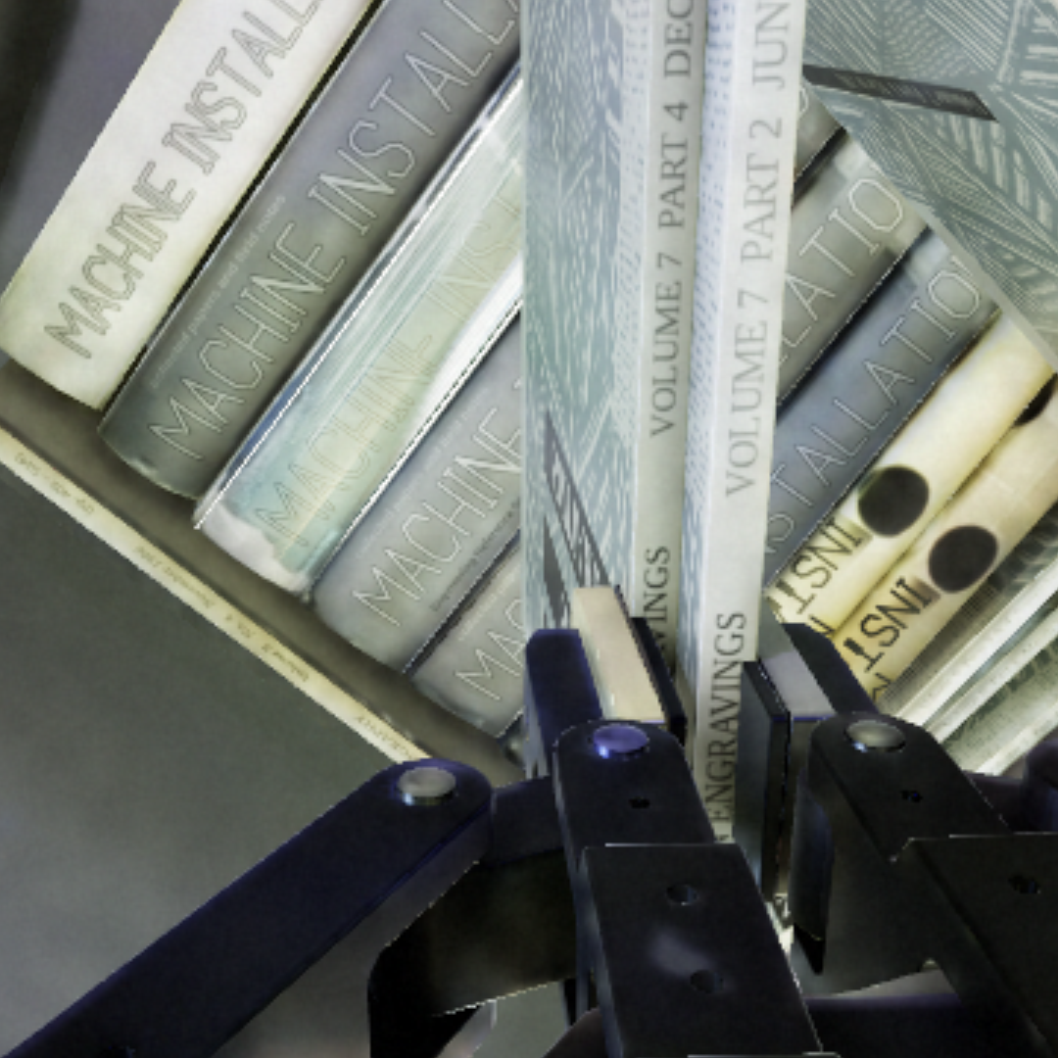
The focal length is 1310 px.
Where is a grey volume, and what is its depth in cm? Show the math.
Location: (260, 333)
Opposite edges: (258, 185), (373, 266)
Size in the image = sqrt((373 - 258)^2 + (266 - 185)^2) = 141 px
Real size: about 3.9 cm
Distance from the camera = focal length * real size / size in the image = 1310 * 3.9 / 141 = 36.2 cm
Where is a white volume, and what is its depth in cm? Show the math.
Location: (116, 227)
Opposite edges: (108, 123), (234, 206)
Size in the image = sqrt((234 - 108)^2 + (206 - 123)^2) = 151 px
Real size: about 4.1 cm
Distance from the camera = focal length * real size / size in the image = 1310 * 4.1 / 151 = 35.6 cm
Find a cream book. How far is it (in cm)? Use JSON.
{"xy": [938, 580], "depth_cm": 42.9}
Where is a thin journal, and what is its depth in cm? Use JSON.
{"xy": [736, 327], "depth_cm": 12.6}
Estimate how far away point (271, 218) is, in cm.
37.0
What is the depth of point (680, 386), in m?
0.141
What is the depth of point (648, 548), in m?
0.147
